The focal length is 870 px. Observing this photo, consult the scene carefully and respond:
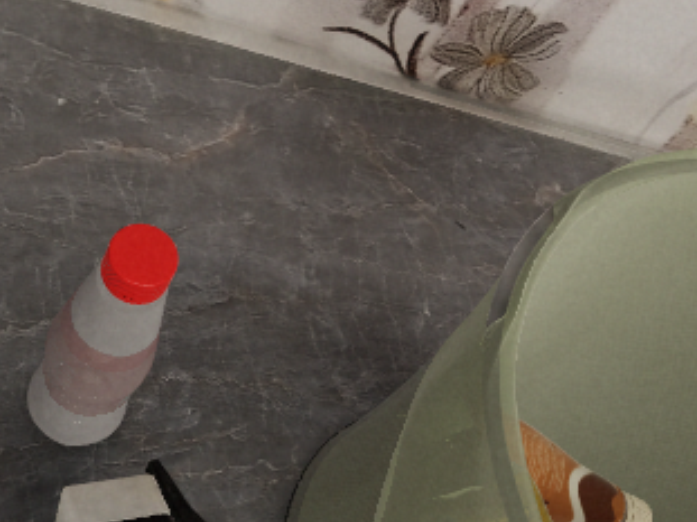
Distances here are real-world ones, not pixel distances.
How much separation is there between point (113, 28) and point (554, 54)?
1.220ft

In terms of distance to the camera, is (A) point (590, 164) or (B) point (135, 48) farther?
(A) point (590, 164)

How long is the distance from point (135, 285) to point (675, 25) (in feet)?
1.871

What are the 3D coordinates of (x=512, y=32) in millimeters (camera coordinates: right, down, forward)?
(133, -189, 745)

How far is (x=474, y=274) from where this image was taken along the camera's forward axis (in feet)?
2.219

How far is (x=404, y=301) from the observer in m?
0.638

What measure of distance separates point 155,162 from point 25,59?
121 millimetres

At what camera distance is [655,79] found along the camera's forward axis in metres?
0.796

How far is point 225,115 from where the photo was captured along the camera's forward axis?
0.649 meters

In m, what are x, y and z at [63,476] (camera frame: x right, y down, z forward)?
(-0.164, 0.124, 0.481)

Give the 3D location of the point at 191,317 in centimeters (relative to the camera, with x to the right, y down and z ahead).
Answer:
(-10.4, 3.7, 56.1)

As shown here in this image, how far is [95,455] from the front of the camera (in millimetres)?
494

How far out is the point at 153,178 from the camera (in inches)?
23.53

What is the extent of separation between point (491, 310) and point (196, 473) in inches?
11.07

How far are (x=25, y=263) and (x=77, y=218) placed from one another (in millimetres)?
49

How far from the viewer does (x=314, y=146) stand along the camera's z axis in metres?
0.670

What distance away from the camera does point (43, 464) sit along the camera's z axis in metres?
0.479

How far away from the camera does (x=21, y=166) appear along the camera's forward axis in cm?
55.9

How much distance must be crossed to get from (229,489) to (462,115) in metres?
0.388
